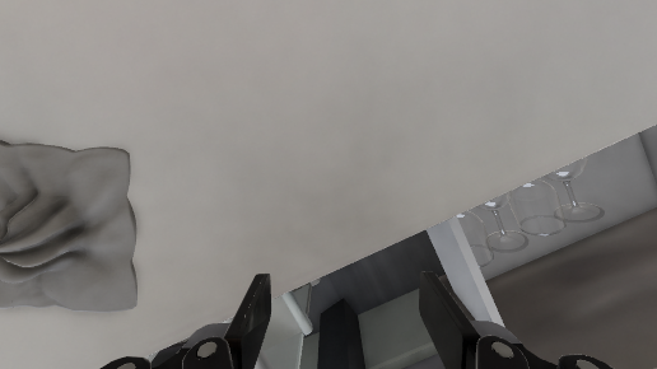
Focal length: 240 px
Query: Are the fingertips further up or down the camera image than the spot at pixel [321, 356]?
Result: up
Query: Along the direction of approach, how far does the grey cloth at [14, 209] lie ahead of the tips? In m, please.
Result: approx. 0.052 m
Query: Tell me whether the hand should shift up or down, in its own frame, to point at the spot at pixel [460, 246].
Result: down
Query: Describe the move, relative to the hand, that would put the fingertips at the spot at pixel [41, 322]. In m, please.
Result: 0.244 m to the left, 0.082 m down, 0.071 m forward
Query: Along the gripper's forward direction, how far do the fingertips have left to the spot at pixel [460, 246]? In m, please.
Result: approx. 0.133 m
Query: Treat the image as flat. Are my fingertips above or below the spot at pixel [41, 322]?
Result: above
